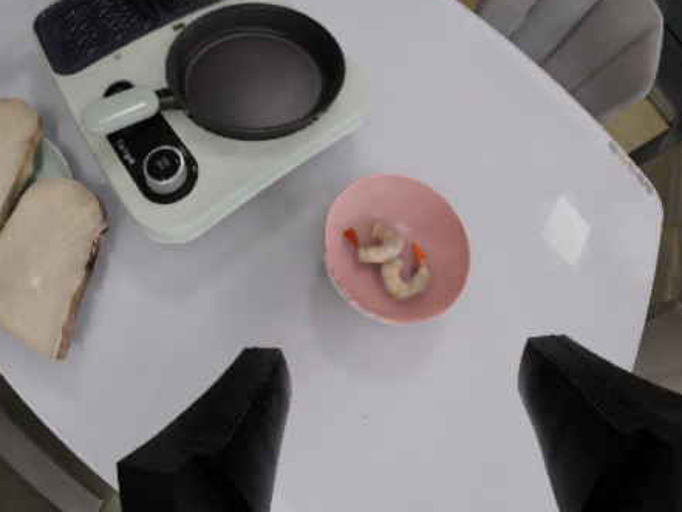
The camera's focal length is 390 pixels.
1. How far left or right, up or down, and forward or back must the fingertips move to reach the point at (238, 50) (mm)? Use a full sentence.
From the current fingertip position, the point at (238, 50) is reached by moving 150 mm left, 148 mm up and 280 mm forward.
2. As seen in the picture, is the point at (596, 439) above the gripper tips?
No.
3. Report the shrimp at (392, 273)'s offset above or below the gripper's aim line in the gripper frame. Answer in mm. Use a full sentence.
The gripper's vertical error to the shrimp at (392, 273), expressed in its own frame, is 60 mm down.
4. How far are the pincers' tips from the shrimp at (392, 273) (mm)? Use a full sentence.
The gap between the jaw tips and the shrimp at (392, 273) is about 227 mm.
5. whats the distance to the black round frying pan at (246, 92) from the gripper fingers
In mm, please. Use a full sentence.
The Euclidean distance from the gripper fingertips to the black round frying pan at (246, 92) is 302 mm.
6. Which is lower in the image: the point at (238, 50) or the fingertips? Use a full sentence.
In the image, the fingertips appear lower than the point at (238, 50).
